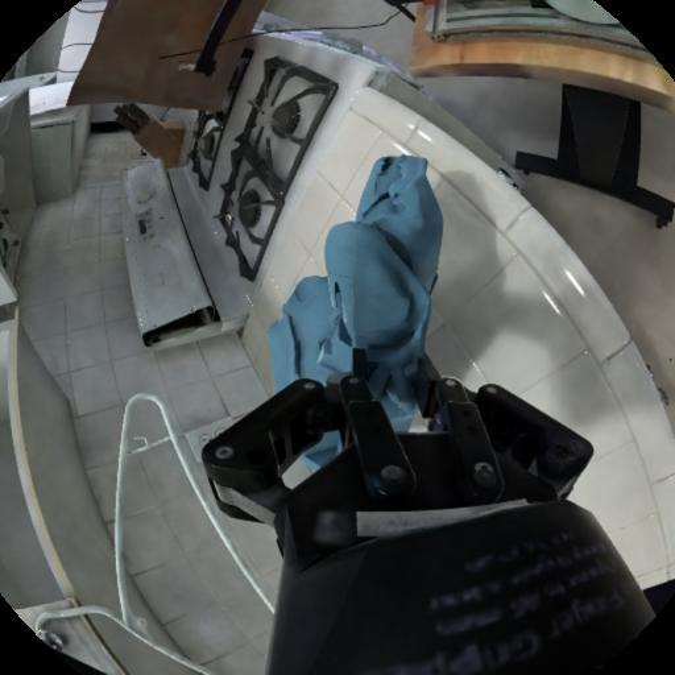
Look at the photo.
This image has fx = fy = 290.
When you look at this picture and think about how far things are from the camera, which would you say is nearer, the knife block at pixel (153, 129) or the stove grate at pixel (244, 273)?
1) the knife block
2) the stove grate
2
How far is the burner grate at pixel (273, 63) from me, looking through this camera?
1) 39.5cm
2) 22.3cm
1
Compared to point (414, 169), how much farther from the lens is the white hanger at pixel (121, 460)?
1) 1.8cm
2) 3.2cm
2
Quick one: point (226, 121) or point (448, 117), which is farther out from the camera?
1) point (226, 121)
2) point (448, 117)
1
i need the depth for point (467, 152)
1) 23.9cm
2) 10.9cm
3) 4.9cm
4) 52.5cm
1
